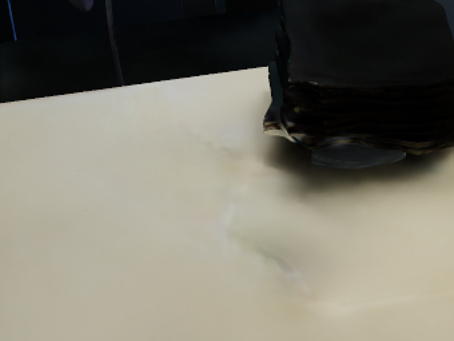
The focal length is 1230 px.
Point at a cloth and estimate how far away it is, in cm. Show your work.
Position in the image: (337, 157)
Opposite edges: (311, 155), (405, 155)
Span in the image = 405 - 311 = 94 px
True span ≈ 9.7 cm
Distance = focal length · true span / span in the image = 1230 · 9.7 / 94 = 126.9 cm
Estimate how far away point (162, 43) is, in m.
1.903
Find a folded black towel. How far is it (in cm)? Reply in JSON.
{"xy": [318, 36], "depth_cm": 126.4}
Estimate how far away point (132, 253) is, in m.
1.133
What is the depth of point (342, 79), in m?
1.197
